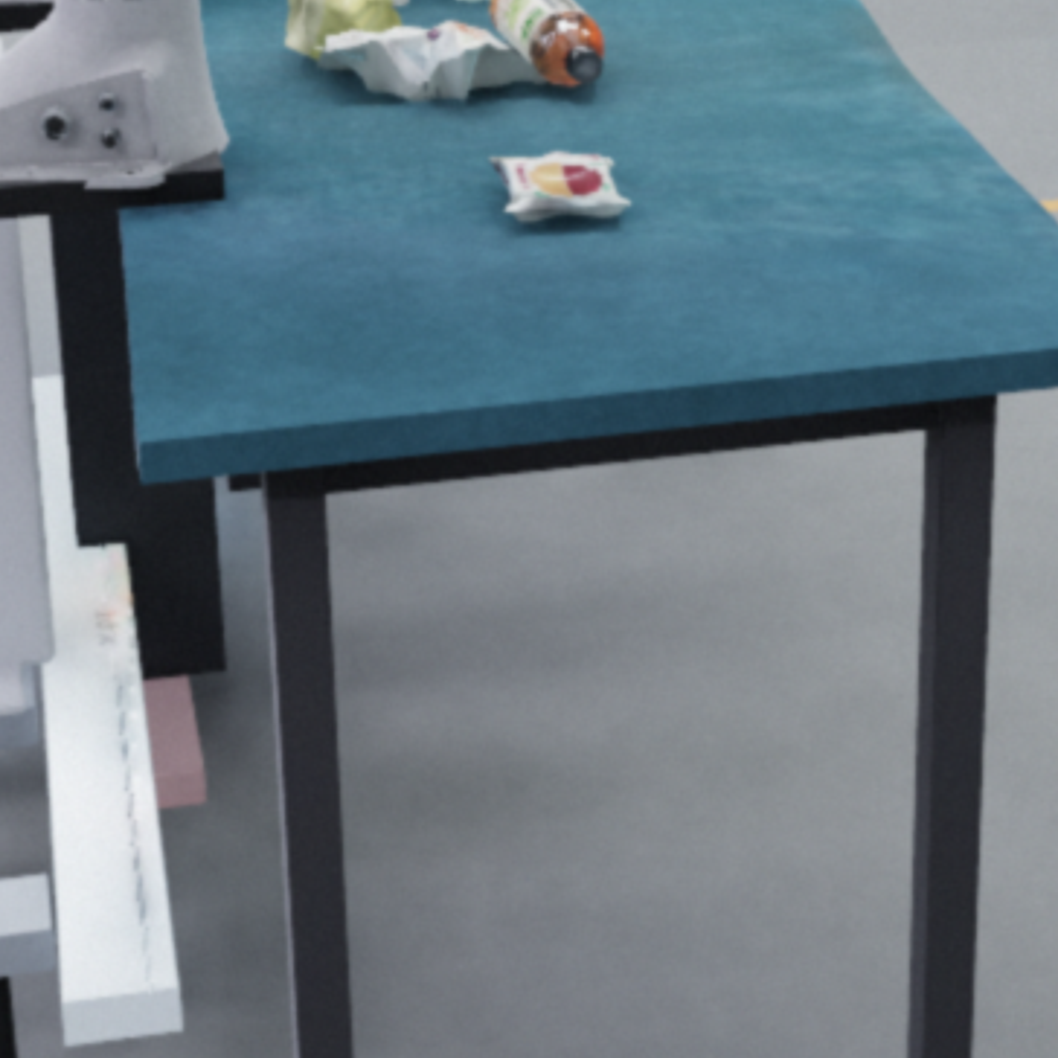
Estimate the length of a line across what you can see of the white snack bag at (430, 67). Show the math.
Real size ~ 6.0 cm
Endpoints: (427, 29), (434, 98)
Apparent size = sqrt((434 - 427)**2 + (98 - 29)**2) = 69 px
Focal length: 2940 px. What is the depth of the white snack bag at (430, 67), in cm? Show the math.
Distance = focal length * real size / apparent size = 2940 * 6.0 / 69 = 255.7 cm
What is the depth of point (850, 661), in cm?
310.2
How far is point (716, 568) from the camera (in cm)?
330.1
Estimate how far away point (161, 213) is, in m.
2.278
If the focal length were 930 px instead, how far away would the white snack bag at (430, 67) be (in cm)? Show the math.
Distance = focal length * real size / apparent size = 930 * 6.0 / 69 = 80.9 cm
